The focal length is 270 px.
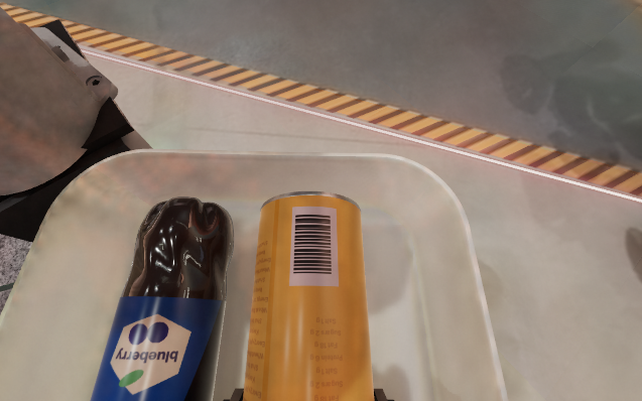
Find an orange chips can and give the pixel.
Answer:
(307, 290)

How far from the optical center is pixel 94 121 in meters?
0.262

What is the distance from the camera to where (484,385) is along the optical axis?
14.1 cm

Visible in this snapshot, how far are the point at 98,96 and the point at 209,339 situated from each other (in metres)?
0.274

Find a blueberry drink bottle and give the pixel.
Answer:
(133, 385)

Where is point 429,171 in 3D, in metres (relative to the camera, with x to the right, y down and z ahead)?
(0.070, -0.019, 0.176)

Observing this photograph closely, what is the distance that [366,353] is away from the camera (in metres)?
0.136

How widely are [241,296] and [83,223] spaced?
119mm

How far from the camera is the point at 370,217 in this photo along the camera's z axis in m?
0.241

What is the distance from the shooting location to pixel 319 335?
125 millimetres

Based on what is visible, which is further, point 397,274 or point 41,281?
point 397,274

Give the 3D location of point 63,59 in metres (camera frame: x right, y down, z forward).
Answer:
(-0.252, -0.138, 0.256)

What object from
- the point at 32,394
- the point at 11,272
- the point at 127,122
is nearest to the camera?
the point at 32,394

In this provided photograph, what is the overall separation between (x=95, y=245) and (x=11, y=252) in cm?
66.9

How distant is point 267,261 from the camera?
0.480 ft

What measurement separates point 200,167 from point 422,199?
6.33 inches

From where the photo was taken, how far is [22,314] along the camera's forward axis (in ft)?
0.464

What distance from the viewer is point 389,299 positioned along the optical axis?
215 millimetres

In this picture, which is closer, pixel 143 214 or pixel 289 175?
pixel 289 175
